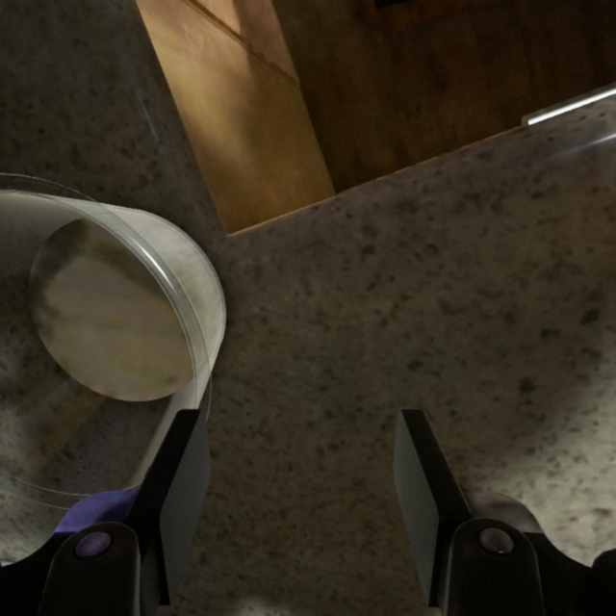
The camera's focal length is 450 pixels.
| the spot at column 505, row 352 distance from lens | 212mm |
| the spot at column 126, row 149 distance from viewpoint | 211mm |
| nearer the camera, the spot at column 192, row 494 or the spot at column 613, row 551 | the spot at column 613, row 551 |
